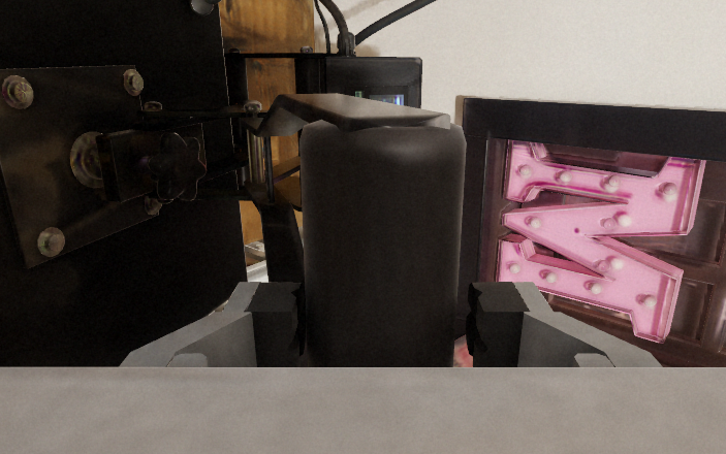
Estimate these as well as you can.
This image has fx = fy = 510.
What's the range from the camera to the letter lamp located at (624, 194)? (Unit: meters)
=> 0.60 m
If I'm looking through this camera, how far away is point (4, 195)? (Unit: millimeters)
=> 334 mm
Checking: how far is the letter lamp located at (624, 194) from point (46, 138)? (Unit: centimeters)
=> 58 cm
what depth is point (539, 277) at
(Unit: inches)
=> 28 in
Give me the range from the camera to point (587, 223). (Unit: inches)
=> 25 in
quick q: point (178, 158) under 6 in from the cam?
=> No
